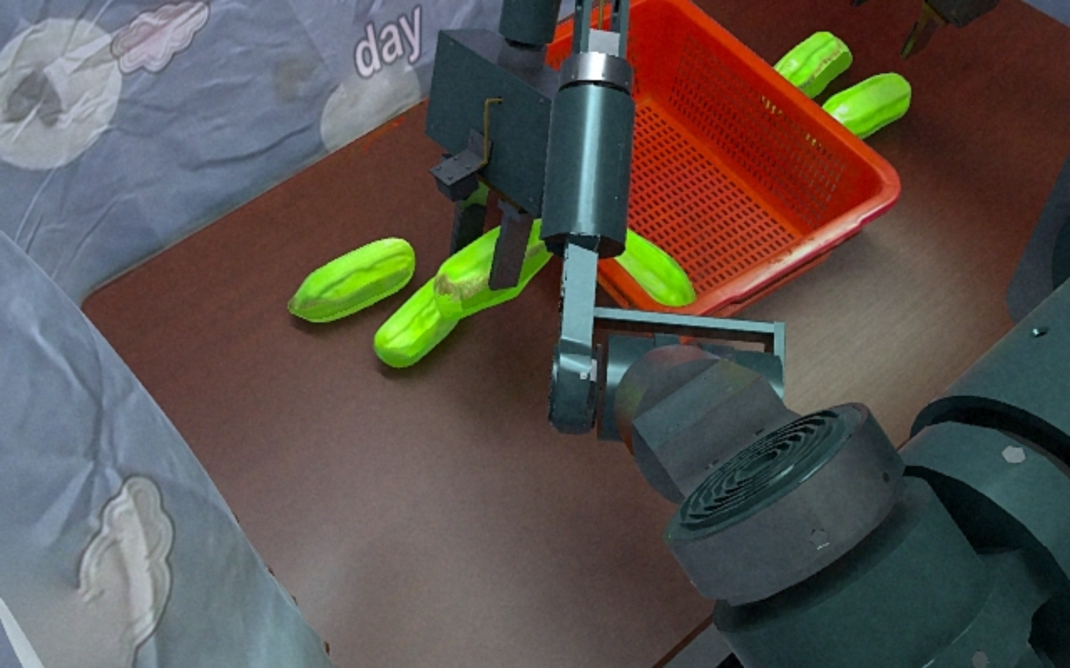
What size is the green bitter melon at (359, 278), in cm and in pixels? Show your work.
Physical size ≈ 11.9 cm
Edge pixels: (291, 311), (414, 253)
Apparent size = √((414 - 291)² + (311 - 253)²) = 136 px
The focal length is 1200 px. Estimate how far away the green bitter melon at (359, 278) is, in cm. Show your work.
Depth = focal length × physical size / apparent size = 1200 × 11.9 / 136 = 105.0 cm
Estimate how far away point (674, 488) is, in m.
0.519
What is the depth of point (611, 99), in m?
0.730
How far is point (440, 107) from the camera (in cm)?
90.2
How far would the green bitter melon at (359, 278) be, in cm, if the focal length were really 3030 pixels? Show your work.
Depth = focal length × physical size / apparent size = 3030 × 11.9 / 136 = 265.1 cm
